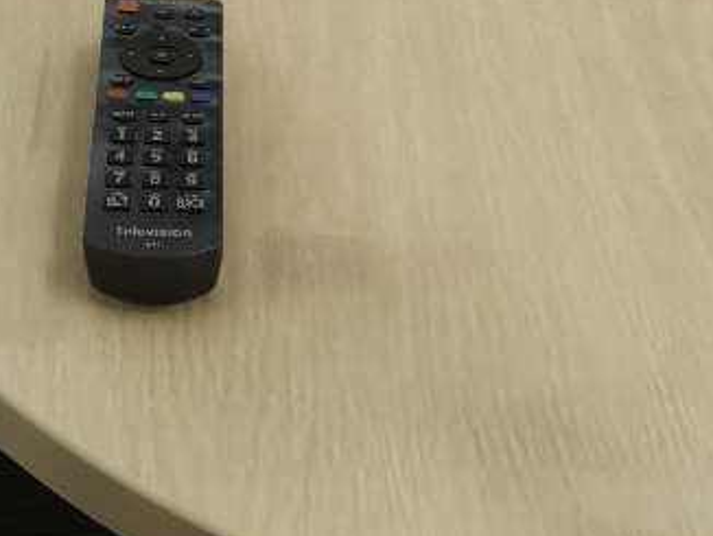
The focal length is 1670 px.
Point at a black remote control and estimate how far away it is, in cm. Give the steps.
Pixel: (158, 230)
Opposite edges: (90, 149), (222, 149)
Apparent span = 222 - 90 = 132 px
Actual span ≈ 4.6 cm
Distance = focal length · actual span / apparent span = 1670 · 4.6 / 132 = 58.2 cm
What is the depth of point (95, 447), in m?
0.514
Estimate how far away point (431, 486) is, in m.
0.512
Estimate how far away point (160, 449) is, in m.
0.515
